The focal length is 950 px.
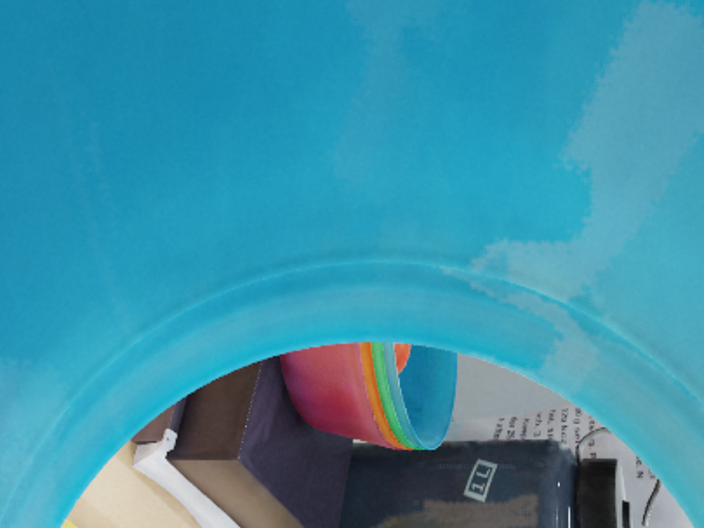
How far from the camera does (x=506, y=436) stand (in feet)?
2.158

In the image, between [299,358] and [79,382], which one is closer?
[79,382]

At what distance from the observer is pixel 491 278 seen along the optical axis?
0.100 m

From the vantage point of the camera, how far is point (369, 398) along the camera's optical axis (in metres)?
0.452

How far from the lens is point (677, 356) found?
89mm

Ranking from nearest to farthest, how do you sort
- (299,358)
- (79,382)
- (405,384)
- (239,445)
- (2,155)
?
(2,155), (79,382), (239,445), (299,358), (405,384)

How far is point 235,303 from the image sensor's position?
10.0 cm

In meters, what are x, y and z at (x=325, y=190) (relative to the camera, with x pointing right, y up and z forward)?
(-0.002, 0.007, 0.089)

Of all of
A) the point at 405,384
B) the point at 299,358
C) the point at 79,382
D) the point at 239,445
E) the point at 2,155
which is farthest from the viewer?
the point at 405,384

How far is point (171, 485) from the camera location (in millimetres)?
472

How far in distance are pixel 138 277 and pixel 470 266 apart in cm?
3.4

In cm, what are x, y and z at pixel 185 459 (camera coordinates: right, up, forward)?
(-7.8, -9.1, 44.0)

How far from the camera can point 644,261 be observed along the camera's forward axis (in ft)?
0.277

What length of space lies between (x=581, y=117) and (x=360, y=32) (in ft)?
0.063

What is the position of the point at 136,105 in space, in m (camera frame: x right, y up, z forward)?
(-0.016, 0.012, 0.070)

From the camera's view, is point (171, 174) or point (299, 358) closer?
point (171, 174)

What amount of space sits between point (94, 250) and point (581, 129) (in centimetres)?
4.1

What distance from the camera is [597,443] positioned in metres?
0.630

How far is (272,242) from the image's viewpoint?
3.66 inches

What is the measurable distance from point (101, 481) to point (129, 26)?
391 mm

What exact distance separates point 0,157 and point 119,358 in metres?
0.036

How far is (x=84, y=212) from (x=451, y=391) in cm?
48.0

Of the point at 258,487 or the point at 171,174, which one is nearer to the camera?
the point at 171,174
